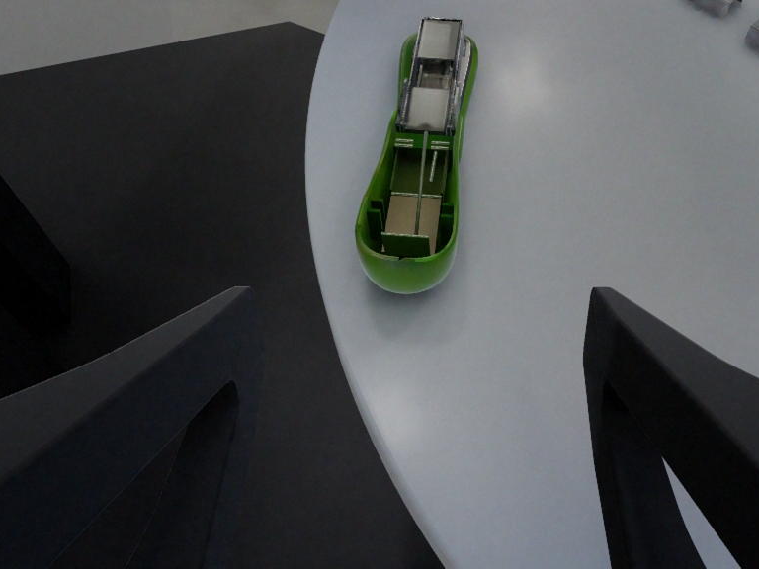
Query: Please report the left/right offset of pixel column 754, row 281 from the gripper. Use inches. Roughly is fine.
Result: Right 4 inches
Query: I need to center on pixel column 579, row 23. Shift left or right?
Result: Right
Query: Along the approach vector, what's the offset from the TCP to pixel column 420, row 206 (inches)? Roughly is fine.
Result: 3 inches
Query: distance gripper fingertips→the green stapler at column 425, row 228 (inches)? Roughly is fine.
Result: 4 inches
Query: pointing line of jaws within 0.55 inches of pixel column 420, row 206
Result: No
